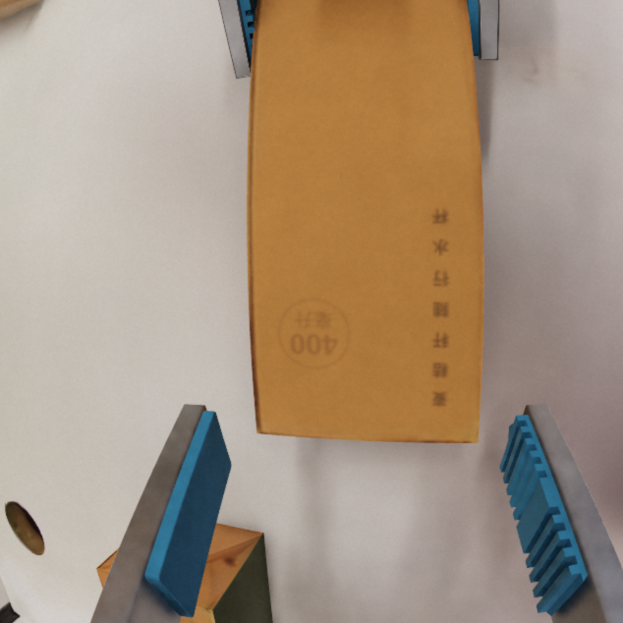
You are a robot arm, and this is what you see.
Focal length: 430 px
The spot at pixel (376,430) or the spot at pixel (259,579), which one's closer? The spot at pixel (376,430) is closest.
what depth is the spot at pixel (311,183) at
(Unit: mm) Close to 116 mm.
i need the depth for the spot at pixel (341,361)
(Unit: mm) That's 119 mm.
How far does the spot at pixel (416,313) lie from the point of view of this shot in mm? I'd say 112 mm.
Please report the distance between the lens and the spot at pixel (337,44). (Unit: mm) About 110 mm.
